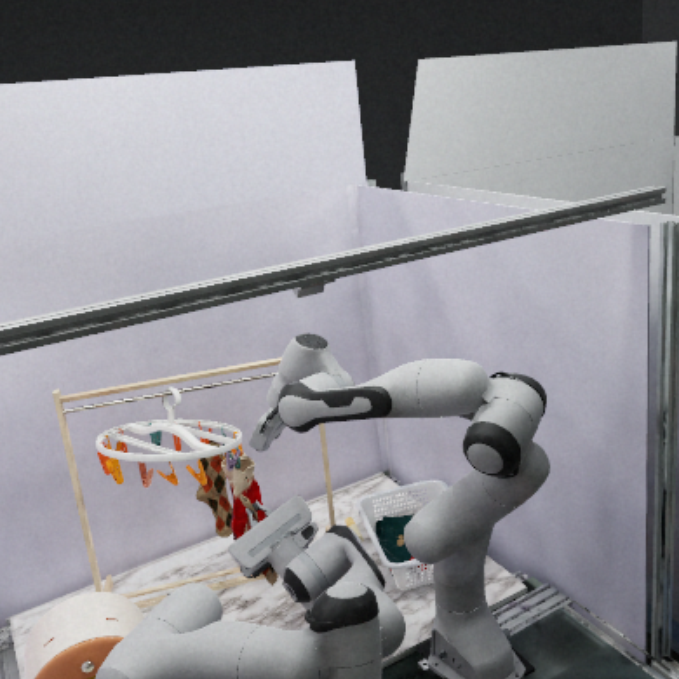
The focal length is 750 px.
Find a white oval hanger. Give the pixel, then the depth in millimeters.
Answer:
(108, 462), 1769 millimeters

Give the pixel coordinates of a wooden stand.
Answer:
(61, 413)

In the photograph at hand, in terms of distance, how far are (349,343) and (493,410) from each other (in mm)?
1038

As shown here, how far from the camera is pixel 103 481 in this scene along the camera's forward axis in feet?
6.774

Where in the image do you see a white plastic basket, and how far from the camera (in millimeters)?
[364, 505], 2140 millimeters

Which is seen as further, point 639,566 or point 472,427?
point 639,566

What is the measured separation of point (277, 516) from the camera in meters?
1.774

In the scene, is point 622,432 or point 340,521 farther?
point 340,521

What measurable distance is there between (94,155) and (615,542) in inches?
58.94

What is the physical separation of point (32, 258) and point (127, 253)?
0.217m

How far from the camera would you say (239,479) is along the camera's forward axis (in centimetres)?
185.3

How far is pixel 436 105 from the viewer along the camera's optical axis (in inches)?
87.35

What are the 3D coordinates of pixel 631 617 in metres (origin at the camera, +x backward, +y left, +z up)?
(-1.621, -0.641, -0.609)

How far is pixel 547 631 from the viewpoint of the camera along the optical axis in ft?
5.596

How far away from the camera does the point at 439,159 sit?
2.271 m

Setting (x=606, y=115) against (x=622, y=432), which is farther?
(x=606, y=115)

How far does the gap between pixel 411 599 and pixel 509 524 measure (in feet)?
1.038

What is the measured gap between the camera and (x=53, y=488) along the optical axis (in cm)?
200.8

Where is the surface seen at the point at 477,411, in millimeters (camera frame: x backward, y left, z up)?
(-1344, -251, -130)

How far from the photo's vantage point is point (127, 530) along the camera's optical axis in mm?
2130
